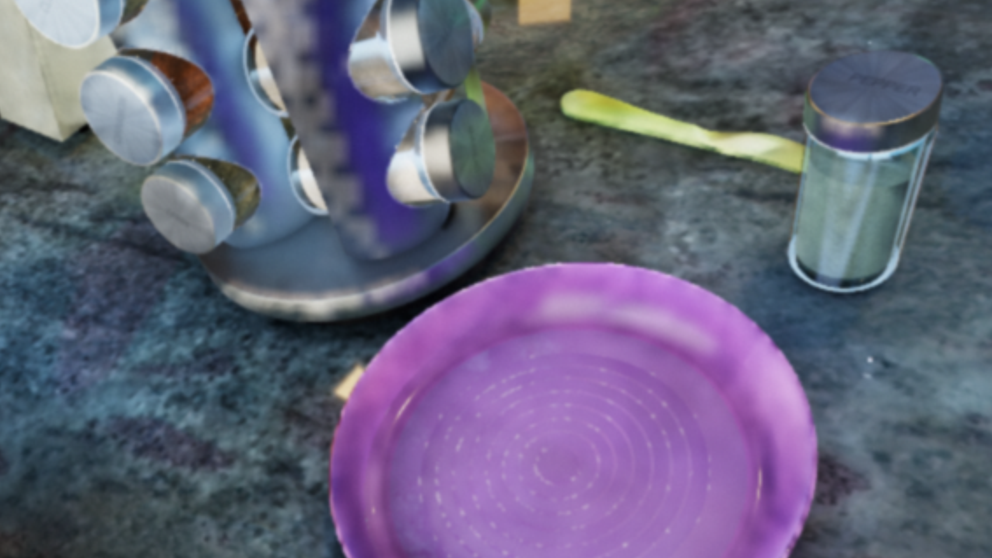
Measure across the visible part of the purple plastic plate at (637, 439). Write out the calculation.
Actual span ~ 18.7 cm
Edges: (329, 468), (816, 468)
Span in pixels = 816 - 329 = 487 px
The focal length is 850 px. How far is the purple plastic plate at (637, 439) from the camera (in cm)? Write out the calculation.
Distance = focal length * actual span / span in pixels = 850 * 18.7 / 487 = 32.6 cm
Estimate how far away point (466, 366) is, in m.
0.39
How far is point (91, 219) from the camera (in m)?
0.55
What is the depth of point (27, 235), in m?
0.56
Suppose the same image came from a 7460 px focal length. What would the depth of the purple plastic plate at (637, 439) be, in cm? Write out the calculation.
Distance = focal length * actual span / span in pixels = 7460 * 18.7 / 487 = 286.5 cm
